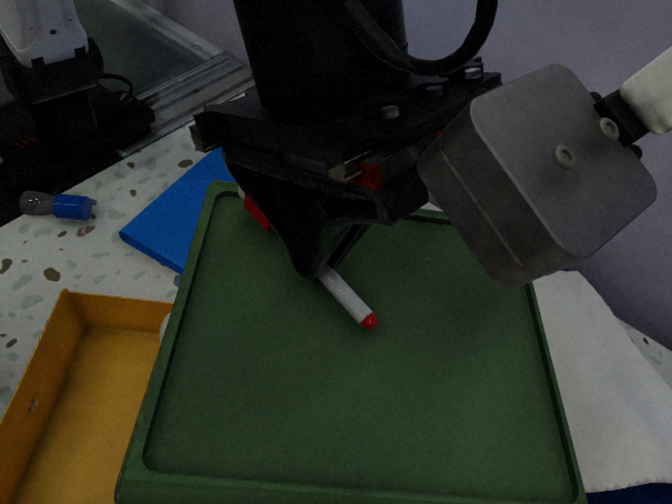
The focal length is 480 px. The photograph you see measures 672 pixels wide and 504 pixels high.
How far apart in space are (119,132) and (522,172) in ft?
1.961

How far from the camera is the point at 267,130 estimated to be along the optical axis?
0.525 ft

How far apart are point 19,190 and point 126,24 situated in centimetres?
39.4

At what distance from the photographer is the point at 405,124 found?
5.71 inches

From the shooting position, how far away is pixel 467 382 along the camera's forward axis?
246mm

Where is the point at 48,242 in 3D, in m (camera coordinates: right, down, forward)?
(-0.308, -0.010, 0.520)

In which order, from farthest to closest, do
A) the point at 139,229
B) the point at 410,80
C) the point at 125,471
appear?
the point at 139,229 > the point at 125,471 > the point at 410,80

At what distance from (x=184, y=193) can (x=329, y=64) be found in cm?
44.6

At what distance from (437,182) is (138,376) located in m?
0.403

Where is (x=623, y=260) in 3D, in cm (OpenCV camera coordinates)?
(33.2, 0.9, 55.3)

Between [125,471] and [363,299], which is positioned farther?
[363,299]

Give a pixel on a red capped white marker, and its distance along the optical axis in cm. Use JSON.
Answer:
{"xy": [355, 300], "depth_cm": 25.0}

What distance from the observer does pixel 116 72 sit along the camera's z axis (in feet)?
2.318

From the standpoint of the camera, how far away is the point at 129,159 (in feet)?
2.006

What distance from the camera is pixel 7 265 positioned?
49.7cm

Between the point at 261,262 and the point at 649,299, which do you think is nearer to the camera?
the point at 261,262

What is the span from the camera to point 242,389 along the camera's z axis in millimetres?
229

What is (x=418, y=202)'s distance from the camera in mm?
156
